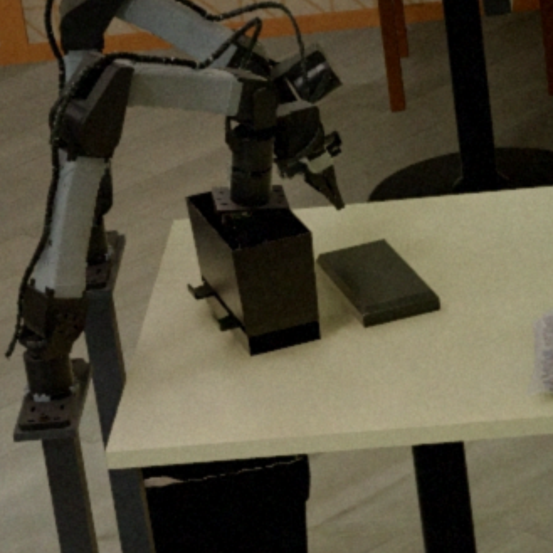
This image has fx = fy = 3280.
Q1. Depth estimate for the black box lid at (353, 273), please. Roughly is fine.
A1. 15 ft, roughly.

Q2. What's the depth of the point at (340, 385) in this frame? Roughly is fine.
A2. I'd estimate 14 ft.

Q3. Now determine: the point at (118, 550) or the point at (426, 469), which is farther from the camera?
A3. Looks like the point at (118, 550).

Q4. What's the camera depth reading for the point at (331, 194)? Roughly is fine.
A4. It's about 16 ft away.

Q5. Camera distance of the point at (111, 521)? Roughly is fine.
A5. Its depth is about 19 ft.

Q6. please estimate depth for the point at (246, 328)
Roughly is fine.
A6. Roughly 15 ft from the viewpoint.

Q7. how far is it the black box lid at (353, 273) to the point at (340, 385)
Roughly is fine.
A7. Around 1 ft.

